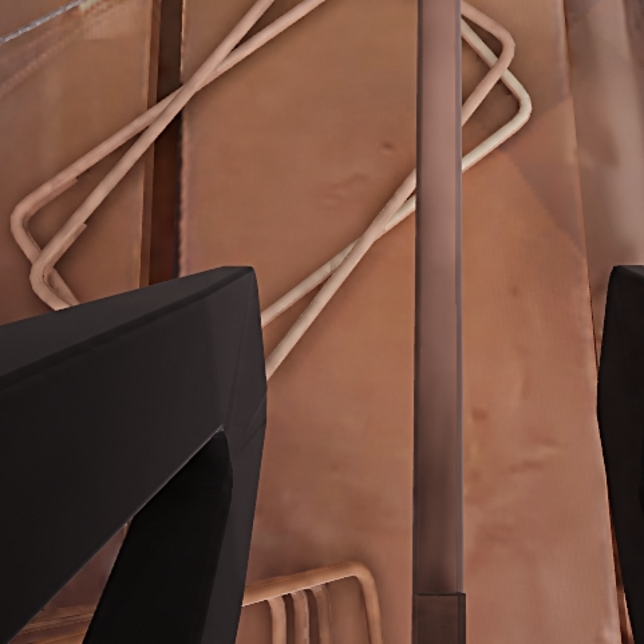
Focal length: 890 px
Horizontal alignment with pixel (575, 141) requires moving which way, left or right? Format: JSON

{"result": "right"}

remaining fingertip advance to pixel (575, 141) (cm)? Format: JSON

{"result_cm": 28.5}

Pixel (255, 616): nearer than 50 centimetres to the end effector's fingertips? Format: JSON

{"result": true}

